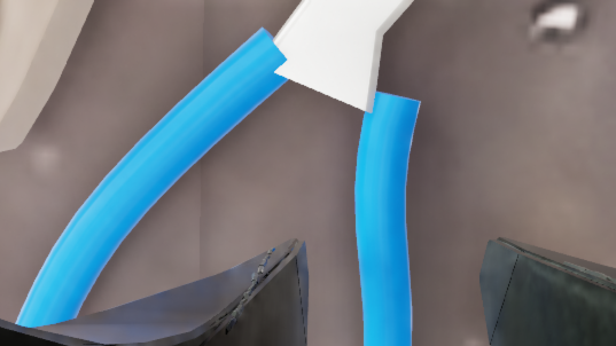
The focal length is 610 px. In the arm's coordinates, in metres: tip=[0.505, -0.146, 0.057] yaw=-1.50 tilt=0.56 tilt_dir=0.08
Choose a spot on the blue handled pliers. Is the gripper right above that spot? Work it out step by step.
Blue handled pliers: pixel (309, 44)
Going straight down, the gripper lands at: (392, 216)
Offset right in the image ≈ -0.016 m
Offset up in the image ≈ 0.032 m
Image right, in the arm's axes = (cos(yaw), sin(yaw)) = (cos(-1.50), sin(-1.50)) = (0.071, -0.997)
Image up, in the arm's axes = (-sin(yaw), cos(yaw)) = (0.997, 0.071)
Move = offset right × image right + offset up × image up = -0.016 × (0.071, -0.997) + 0.032 × (0.997, 0.071) = (0.031, 0.018) m
New position = tip + move = (0.505, -0.146) + (0.031, 0.018) = (0.536, -0.128) m
Length of the move = √(0.031² + 0.018²) = 0.036 m
Lined up (within 0.02 m)? 0.036 ≥ 0.02, so no
